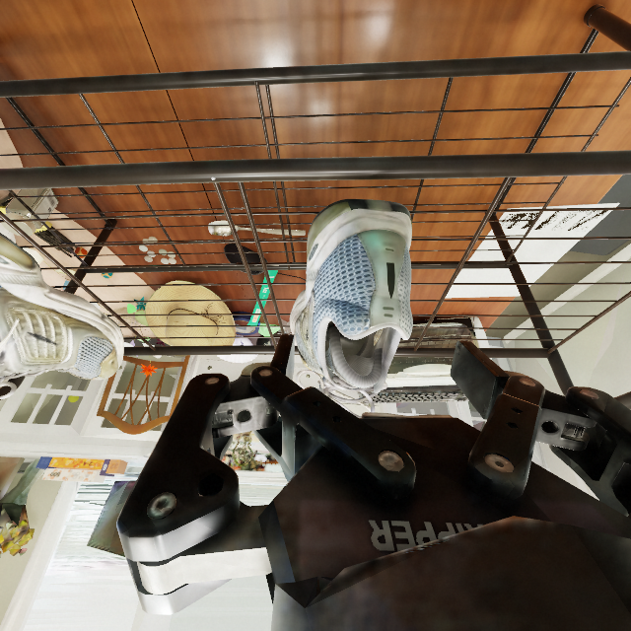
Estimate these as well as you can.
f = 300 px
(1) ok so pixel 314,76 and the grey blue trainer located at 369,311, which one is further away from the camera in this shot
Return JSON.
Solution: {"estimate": "pixel 314,76"}
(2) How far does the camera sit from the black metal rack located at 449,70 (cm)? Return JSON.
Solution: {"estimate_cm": 28.9}
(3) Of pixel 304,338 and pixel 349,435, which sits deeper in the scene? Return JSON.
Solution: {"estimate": "pixel 304,338"}
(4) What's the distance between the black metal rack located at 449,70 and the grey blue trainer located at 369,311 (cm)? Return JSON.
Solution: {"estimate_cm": 27.8}
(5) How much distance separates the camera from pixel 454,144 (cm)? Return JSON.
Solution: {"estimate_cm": 48.9}
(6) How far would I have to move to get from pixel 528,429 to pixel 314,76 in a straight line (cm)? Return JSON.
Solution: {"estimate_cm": 35.0}
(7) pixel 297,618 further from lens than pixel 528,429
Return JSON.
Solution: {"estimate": false}
